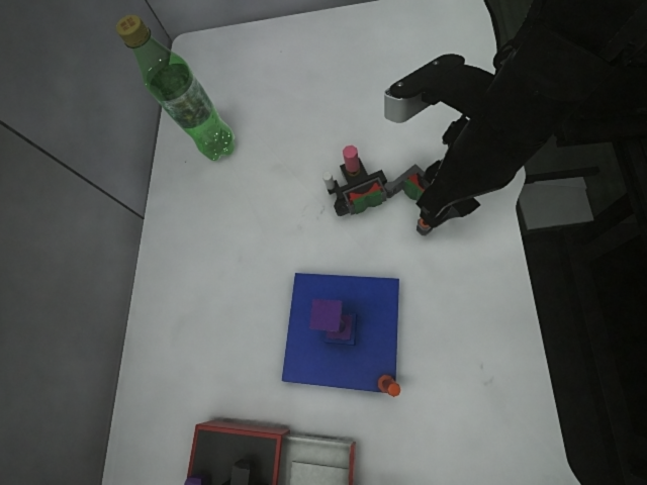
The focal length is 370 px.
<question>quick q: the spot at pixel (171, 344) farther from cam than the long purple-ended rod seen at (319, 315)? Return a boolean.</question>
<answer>true</answer>
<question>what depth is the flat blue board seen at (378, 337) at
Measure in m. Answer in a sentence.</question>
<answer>The scene depth at the flat blue board seen at (378, 337) is 0.48 metres.</answer>
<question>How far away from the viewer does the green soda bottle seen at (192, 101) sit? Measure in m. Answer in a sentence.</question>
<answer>Looking through the camera, the green soda bottle seen at (192, 101) is about 0.50 metres away.</answer>
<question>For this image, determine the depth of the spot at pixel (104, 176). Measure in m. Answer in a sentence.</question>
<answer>The z-distance from the camera to the spot at pixel (104, 176) is 0.54 metres.</answer>
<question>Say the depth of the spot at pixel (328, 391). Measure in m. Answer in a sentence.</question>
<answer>The distance between the lens and the spot at pixel (328, 391) is 0.48 metres.</answer>
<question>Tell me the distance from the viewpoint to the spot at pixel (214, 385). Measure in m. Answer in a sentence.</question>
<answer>The distance between the lens and the spot at pixel (214, 385) is 0.51 metres.</answer>
